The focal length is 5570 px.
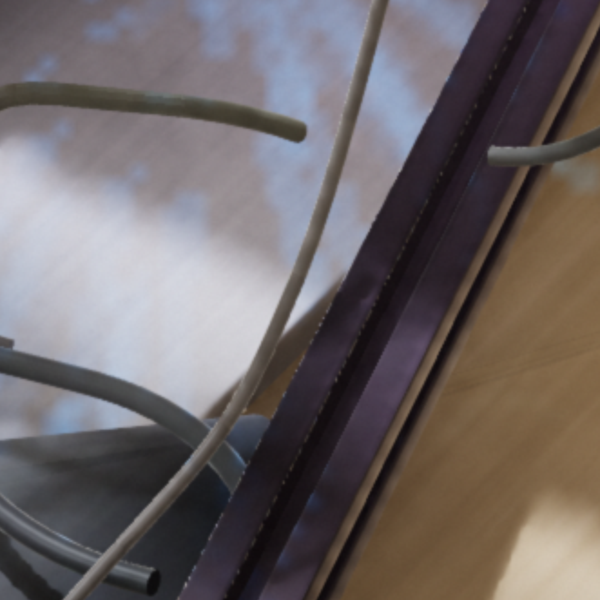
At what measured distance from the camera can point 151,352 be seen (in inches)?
49.92

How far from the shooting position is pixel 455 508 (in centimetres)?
125.2

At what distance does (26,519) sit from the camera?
3.928 ft

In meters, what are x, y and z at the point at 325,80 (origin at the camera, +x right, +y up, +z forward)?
(0.006, 0.052, 1.331)

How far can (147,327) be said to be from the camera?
1274mm

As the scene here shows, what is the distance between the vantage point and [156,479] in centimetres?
123.2

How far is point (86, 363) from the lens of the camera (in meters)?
1.266

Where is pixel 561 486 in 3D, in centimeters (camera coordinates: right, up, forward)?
(5.9, -4.2, 125.7)

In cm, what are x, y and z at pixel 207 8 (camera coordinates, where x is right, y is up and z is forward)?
(-2.2, 7.1, 135.0)

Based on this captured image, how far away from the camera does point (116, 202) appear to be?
130.3cm

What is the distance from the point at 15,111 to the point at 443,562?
0.166 metres

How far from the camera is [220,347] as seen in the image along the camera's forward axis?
126.9cm

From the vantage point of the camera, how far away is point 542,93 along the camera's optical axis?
4.217 ft
